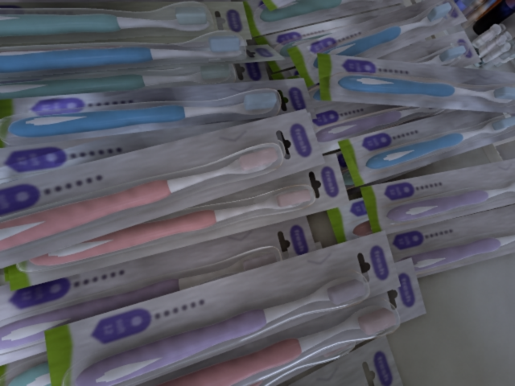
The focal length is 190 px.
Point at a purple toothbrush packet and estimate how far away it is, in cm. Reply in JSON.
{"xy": [104, 359], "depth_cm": 10.3}
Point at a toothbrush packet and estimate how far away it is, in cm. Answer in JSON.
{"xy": [386, 85], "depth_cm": 16.1}
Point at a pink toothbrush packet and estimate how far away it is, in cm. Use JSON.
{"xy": [294, 190], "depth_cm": 13.4}
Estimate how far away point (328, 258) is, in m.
0.14
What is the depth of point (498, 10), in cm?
112.4
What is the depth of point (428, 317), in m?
0.18
